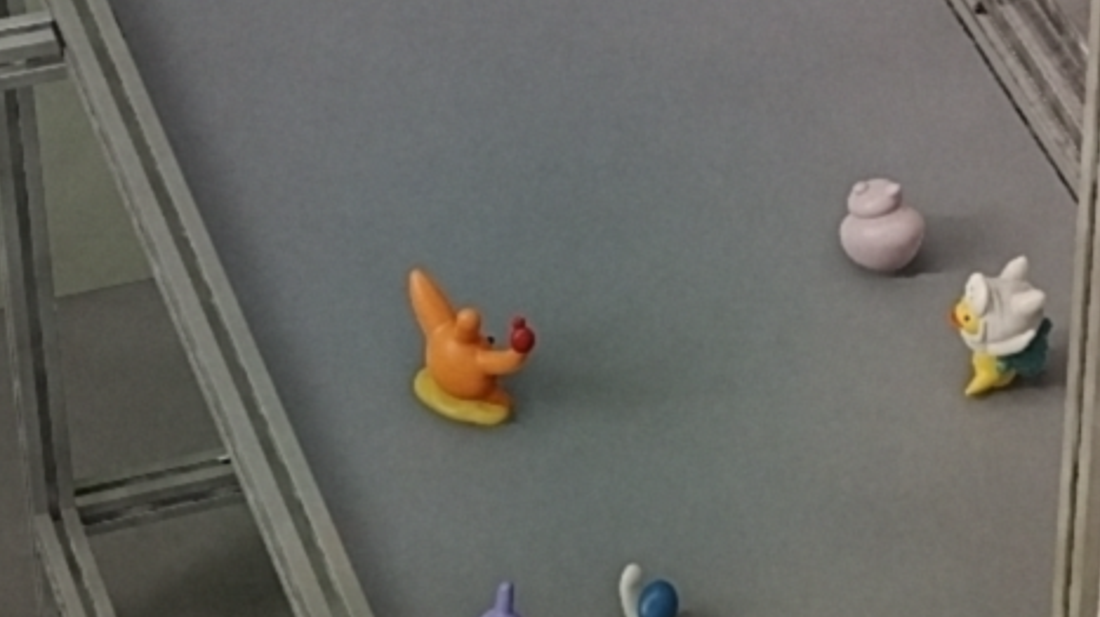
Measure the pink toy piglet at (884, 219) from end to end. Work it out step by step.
Actual span ≈ 4.9 cm
Edges: (871, 268), (894, 183)
Span in the image = √((894 - 871)² + (268 - 183)²) = 88 px
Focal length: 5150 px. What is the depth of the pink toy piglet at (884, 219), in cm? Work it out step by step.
Distance from the camera = focal length × actual span / span in the image = 5150 × 4.9 / 88 = 286.8 cm
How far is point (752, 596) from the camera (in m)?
2.566
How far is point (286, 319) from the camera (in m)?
2.742
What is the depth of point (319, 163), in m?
2.849
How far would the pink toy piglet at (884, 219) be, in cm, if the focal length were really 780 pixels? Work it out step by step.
Distance from the camera = focal length × actual span / span in the image = 780 × 4.9 / 88 = 43.4 cm
